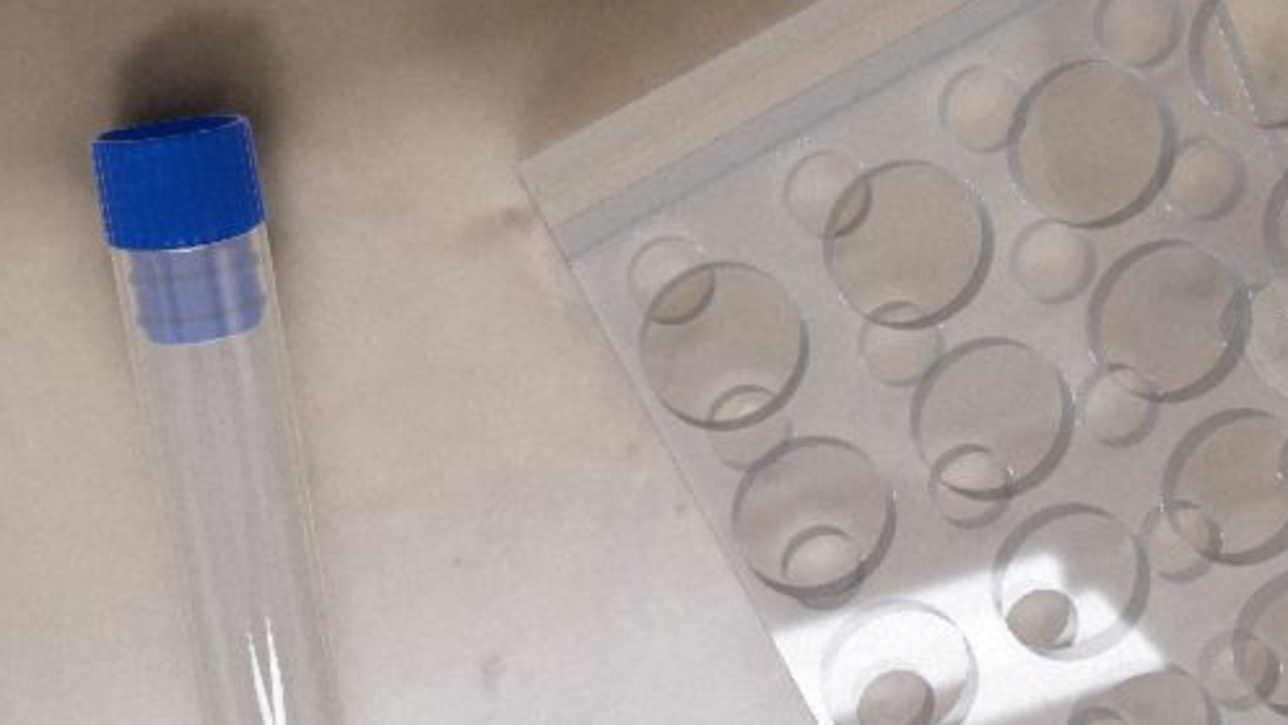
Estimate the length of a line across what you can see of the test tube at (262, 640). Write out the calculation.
Real span ≈ 1.4 cm
Endpoints: (190, 653), (329, 629)
Apparent span = √((329 - 190)² + (653 - 629)²) = 141 px
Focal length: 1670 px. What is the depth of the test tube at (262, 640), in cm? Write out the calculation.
Distance from the camera = focal length · real span / apparent span = 1670 · 1.4 / 141 = 16.6 cm
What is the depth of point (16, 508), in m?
0.18
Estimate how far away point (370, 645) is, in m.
0.19
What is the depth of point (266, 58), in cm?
17.1
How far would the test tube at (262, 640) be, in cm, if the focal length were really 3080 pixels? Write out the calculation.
Distance from the camera = focal length · real span / apparent span = 3080 · 1.4 / 141 = 30.6 cm
